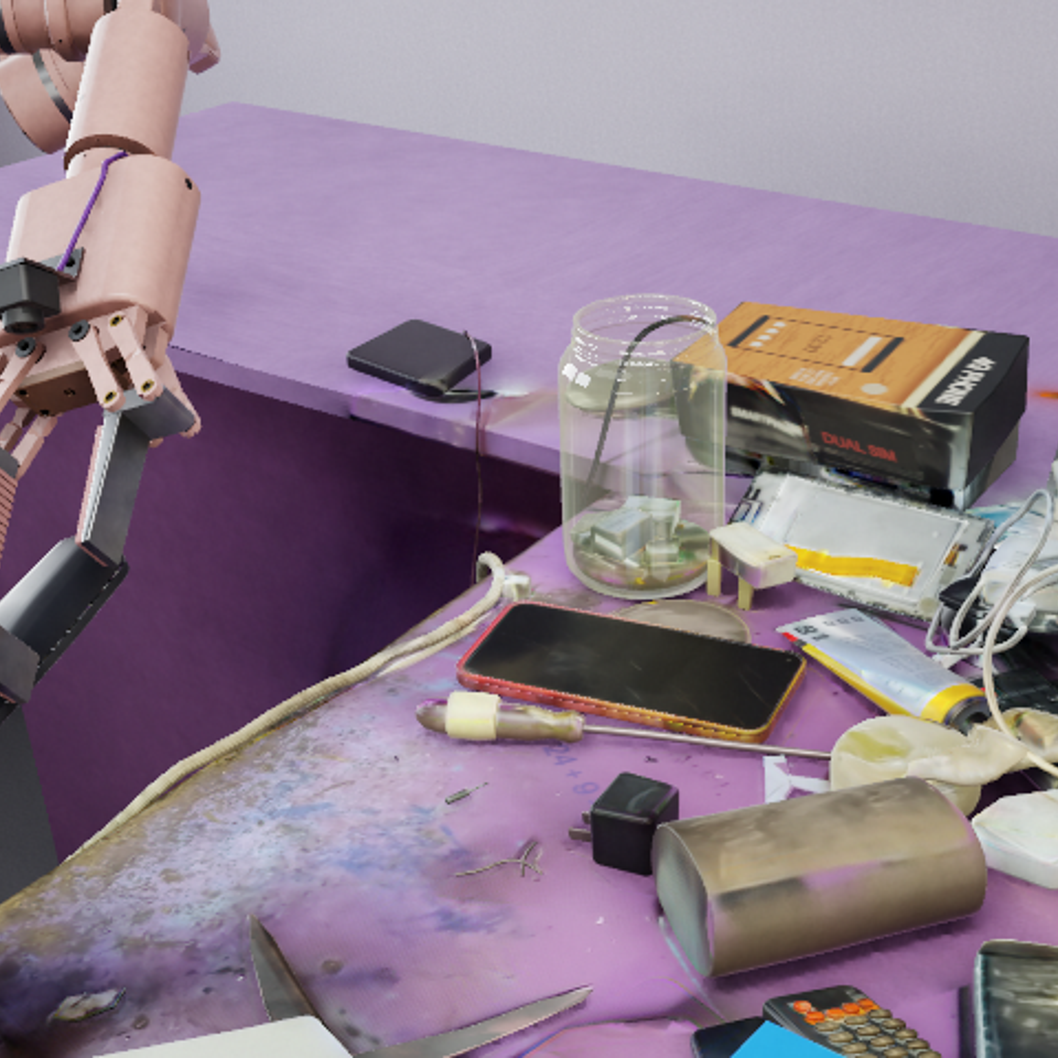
the clear glass jar width, estimated:
9 centimetres
the brown cylinder breadth:
6 centimetres
max dimension of the clear glass jar:
17 centimetres
depth to the clear glass jar:
91 centimetres
sensor-to-black flat box at [433, 349] distance:
123 centimetres
